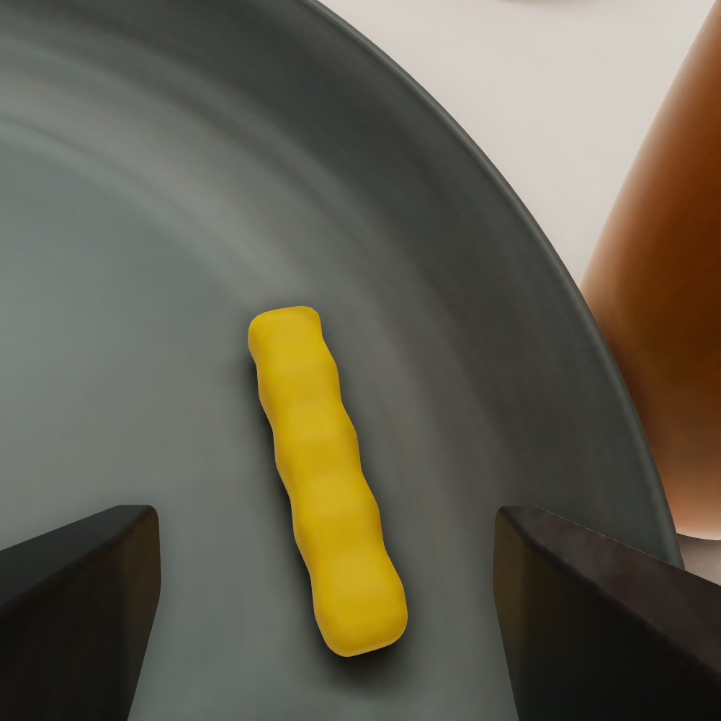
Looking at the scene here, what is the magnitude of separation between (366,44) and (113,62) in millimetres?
54

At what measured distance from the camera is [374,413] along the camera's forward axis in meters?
0.13

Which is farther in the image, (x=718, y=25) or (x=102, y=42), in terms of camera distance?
(x=102, y=42)

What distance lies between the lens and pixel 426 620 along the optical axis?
120mm

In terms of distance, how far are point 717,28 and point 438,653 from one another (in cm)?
9.0

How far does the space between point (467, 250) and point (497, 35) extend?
0.334ft

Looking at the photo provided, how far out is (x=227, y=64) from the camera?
0.15 meters

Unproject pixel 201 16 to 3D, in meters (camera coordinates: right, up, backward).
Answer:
(-0.030, 0.064, -0.144)

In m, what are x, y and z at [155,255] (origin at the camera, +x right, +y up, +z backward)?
(-0.037, 0.019, -0.141)

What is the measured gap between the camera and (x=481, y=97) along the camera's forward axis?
190mm

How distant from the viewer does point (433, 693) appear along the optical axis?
0.376 feet

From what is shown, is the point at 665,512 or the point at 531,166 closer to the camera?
the point at 665,512

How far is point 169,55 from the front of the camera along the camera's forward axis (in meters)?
0.15

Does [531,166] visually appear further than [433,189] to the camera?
Yes

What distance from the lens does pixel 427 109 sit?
130 millimetres

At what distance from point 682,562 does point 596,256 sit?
1.89 inches

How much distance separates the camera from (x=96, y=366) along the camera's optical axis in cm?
12.8
